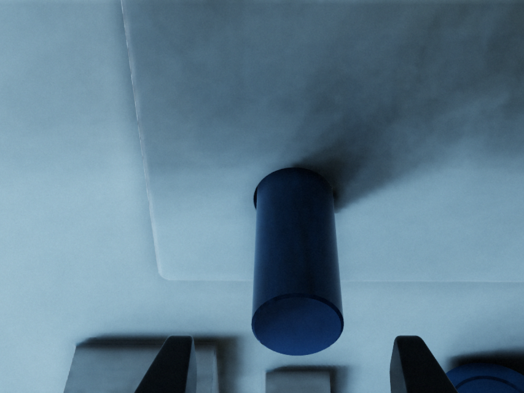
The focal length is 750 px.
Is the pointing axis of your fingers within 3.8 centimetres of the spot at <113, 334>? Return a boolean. false
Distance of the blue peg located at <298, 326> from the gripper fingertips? Something like 0.2 inches.
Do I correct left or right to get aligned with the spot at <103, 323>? left
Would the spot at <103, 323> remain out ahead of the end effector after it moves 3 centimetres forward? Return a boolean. true
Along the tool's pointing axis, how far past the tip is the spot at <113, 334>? 2.0 inches forward.
